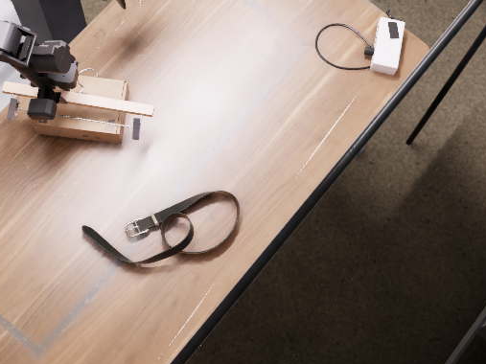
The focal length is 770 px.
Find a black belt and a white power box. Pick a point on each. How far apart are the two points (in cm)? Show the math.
Black belt: pixel (143, 225), depth ≈ 186.0 cm
White power box: pixel (388, 48), depth ≈ 200.7 cm
Offset in the image plane ≈ 77.0 cm
Depth offset = 200.7 − 186.0 = 14.7 cm
Distance = √(offset in the image plane² + depth offset²) = √(77.0² + 14.7²) = 78.4 cm
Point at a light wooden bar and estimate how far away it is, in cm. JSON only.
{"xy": [141, 109], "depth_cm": 182.7}
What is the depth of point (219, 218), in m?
1.891
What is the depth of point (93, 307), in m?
1.809
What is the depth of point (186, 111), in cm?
195.4
